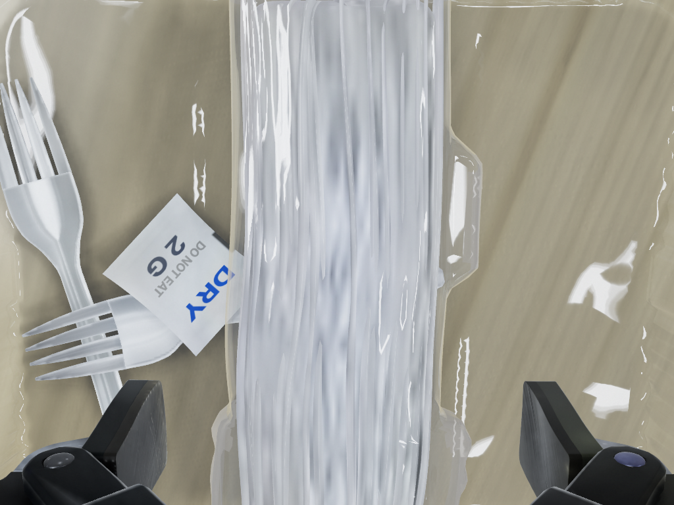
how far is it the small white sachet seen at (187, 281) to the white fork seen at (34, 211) ~6.2 cm
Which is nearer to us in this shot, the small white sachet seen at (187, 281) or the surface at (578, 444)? the surface at (578, 444)
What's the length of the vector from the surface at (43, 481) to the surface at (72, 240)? ~15.4 cm
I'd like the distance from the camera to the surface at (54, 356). ~25.8 cm
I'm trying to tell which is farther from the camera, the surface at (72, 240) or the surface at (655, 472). the surface at (72, 240)
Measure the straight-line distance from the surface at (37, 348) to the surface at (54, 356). ~0.7 cm
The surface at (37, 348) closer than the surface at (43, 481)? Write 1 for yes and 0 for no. 0
